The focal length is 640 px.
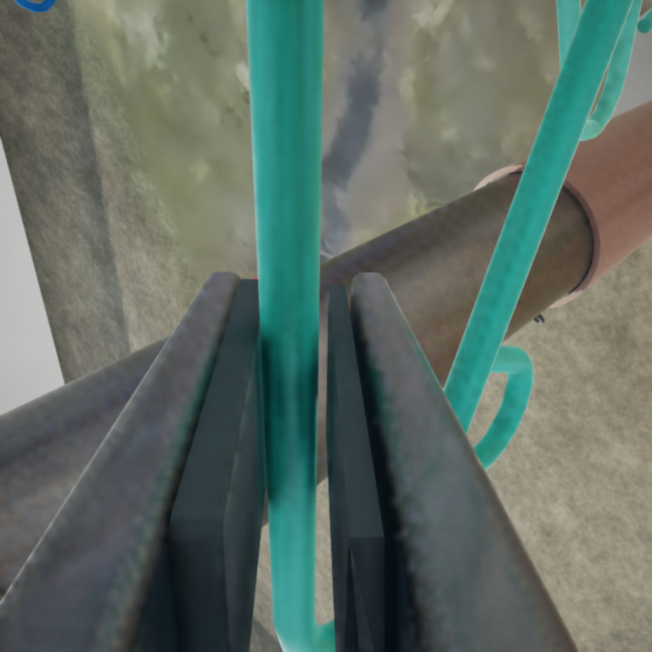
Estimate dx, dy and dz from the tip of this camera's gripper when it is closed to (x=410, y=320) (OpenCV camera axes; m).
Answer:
(0.071, -0.009, 0.430)

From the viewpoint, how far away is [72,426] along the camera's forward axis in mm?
367

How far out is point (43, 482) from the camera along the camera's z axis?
1.115ft

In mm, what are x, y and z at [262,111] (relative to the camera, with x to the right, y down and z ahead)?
(-5, -16, 47)

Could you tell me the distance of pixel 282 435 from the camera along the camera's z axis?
63 mm

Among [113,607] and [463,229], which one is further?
[463,229]

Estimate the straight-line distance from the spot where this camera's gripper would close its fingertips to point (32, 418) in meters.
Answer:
0.341

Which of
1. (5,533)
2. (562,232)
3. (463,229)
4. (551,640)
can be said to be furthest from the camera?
(562,232)

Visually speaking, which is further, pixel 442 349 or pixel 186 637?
pixel 442 349

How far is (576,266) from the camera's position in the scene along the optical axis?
0.686m

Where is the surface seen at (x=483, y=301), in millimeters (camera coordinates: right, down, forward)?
(22, -3, 91)

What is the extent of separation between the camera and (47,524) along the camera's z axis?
1.085 ft

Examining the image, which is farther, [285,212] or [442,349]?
[442,349]

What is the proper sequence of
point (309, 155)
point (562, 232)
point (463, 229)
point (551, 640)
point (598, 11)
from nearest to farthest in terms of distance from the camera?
1. point (551, 640)
2. point (309, 155)
3. point (598, 11)
4. point (463, 229)
5. point (562, 232)

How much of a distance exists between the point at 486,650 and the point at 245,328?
3.9 cm

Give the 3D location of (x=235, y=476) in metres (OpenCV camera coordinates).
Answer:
(-0.006, 0.010, 0.042)

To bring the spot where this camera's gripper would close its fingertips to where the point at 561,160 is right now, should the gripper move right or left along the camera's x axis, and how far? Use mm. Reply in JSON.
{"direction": "right", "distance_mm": 35}

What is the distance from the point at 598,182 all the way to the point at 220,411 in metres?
0.753

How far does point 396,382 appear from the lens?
0.050 m

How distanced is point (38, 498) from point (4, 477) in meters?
0.022

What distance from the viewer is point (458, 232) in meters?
0.592

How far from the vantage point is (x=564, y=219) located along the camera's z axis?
2.196 feet

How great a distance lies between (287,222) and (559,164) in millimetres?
50

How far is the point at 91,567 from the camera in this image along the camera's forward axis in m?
0.032

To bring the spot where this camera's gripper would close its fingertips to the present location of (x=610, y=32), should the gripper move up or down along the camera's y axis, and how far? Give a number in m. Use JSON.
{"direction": "up", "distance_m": 0.041}

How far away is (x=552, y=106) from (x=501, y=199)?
599mm

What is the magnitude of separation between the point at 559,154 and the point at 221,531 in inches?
2.74
